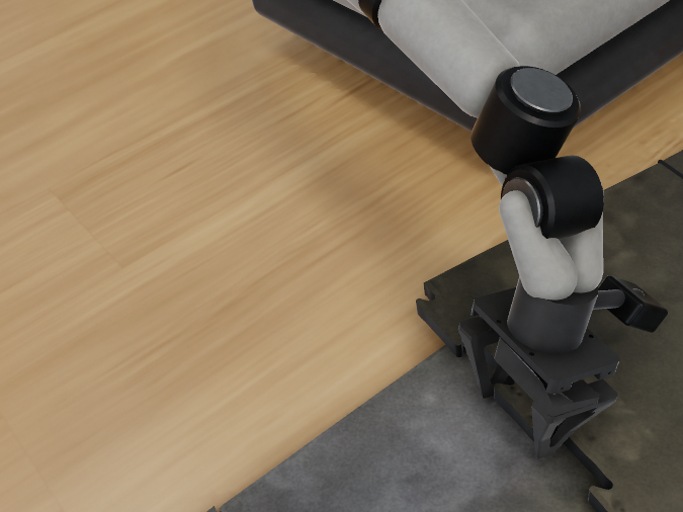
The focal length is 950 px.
1. Depth-wise, which is further back, the spot at pixel (x=418, y=107) or the spot at pixel (x=512, y=346)?
The spot at pixel (x=418, y=107) is deeper.
2. Please estimate how far the spot at pixel (x=516, y=273) lies from the spot at pixel (x=140, y=92).
Somewhere around 61.1 centimetres.
3. the camera and the spot at pixel (x=140, y=92) more than 97 centimetres apart? Return a boolean.
true
